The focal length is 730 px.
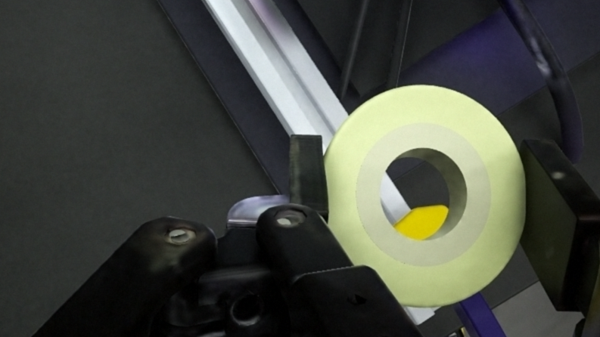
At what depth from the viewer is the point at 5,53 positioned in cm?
36.9

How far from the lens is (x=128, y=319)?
0.099 m

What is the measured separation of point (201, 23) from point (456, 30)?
4.87 inches

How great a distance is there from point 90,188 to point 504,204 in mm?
248

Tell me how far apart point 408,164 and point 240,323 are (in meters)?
0.236

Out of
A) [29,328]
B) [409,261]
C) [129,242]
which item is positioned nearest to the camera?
[129,242]

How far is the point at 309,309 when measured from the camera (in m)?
0.099

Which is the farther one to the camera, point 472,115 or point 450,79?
point 450,79

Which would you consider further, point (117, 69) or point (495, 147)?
point (117, 69)

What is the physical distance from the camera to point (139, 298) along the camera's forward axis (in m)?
0.103

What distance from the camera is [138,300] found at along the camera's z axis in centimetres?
10.2

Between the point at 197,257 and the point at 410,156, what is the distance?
7.8 centimetres

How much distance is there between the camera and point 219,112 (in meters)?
0.366

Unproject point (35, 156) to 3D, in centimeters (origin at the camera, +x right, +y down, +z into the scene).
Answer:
(-13.3, -0.6, 36.2)

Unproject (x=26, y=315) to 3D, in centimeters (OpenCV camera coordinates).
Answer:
(-13.4, 7.2, 35.3)

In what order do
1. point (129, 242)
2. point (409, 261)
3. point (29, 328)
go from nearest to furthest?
point (129, 242) → point (409, 261) → point (29, 328)

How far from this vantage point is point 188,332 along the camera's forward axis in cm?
12.5

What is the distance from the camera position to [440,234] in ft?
0.546

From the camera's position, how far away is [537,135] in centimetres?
36.6

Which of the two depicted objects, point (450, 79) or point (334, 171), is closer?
point (334, 171)

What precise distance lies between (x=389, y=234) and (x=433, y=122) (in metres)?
0.027

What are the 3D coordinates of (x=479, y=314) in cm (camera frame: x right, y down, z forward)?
(6.9, 5.6, 28.2)

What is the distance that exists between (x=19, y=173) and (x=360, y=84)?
0.175 meters
